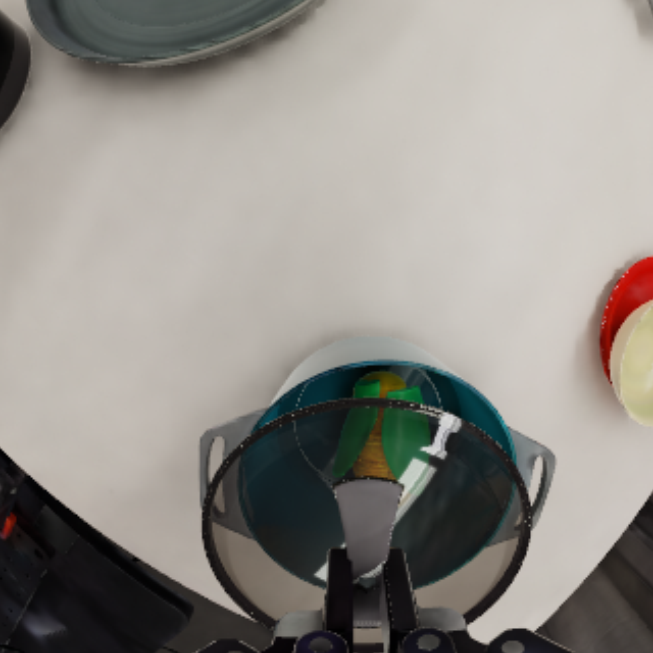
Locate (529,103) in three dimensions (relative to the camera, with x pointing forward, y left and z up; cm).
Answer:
(21.0, -12.1, 13.0)

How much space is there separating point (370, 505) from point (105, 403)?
0.20 meters

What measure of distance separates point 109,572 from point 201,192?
346 mm

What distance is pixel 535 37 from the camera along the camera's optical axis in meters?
0.20

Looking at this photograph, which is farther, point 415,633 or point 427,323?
point 427,323

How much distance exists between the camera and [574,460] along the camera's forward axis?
0.24 m

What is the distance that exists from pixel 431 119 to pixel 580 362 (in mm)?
172

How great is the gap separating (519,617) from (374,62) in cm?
40.8

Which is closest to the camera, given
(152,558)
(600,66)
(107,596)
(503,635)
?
(503,635)

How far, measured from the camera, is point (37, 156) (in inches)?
8.92

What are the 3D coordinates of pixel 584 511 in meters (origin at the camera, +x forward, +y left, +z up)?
(0.248, -0.178, -0.137)

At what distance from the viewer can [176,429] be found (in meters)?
0.25

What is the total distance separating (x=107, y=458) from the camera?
10.01 inches

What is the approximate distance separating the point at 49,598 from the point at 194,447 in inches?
12.88

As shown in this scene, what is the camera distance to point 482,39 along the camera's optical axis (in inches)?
8.07

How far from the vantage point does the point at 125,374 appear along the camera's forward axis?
0.802 ft

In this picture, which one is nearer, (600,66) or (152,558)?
(600,66)

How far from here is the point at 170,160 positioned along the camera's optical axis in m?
0.22

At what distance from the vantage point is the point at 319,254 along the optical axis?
229mm

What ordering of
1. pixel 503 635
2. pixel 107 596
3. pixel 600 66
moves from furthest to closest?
pixel 107 596 > pixel 600 66 > pixel 503 635

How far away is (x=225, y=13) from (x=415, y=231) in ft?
0.57

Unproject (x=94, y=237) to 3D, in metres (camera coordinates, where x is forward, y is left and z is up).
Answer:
(0.233, 0.143, 0.050)

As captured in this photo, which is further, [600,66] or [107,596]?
[107,596]
